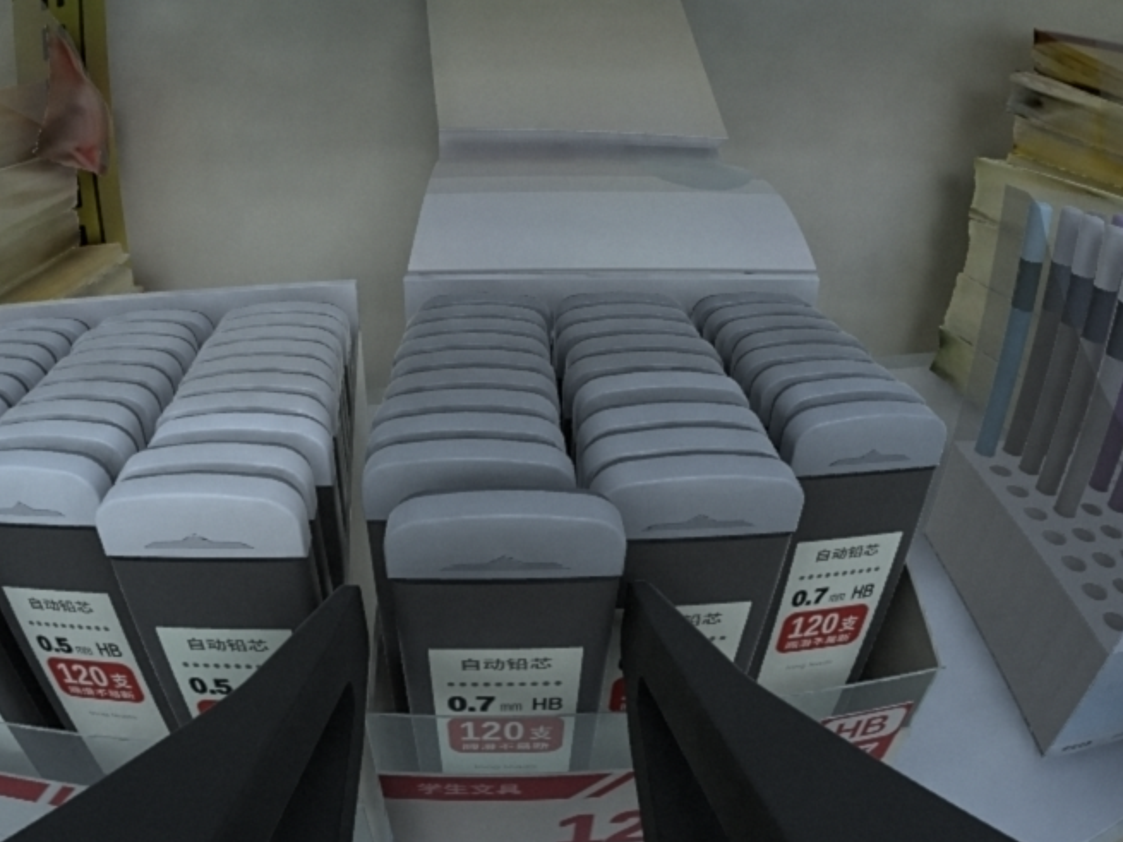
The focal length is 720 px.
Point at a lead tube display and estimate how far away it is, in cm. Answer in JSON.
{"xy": [535, 151], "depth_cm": 26.0}
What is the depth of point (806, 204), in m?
0.38
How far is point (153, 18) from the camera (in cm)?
30.7
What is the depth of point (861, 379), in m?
0.13
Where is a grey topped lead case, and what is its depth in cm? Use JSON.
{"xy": [515, 599], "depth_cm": 9.8}
